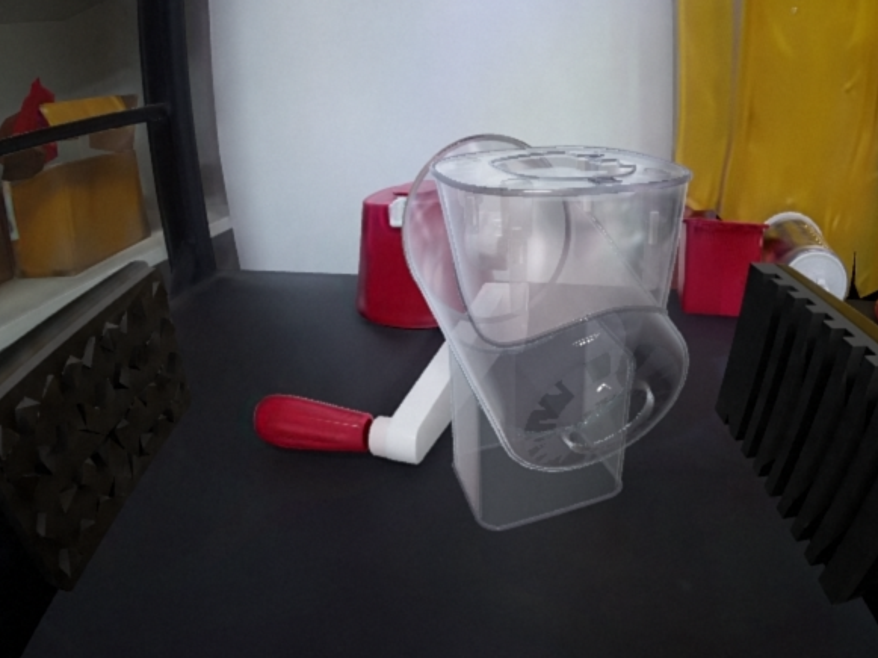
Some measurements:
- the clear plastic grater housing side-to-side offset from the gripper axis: right 3 cm
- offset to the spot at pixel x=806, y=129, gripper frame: right 28 cm, up 1 cm, forward 33 cm
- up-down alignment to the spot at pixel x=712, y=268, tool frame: down 9 cm
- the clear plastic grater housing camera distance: 14 cm
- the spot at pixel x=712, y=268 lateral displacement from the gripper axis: right 19 cm
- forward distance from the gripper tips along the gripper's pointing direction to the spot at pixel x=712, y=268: 28 cm
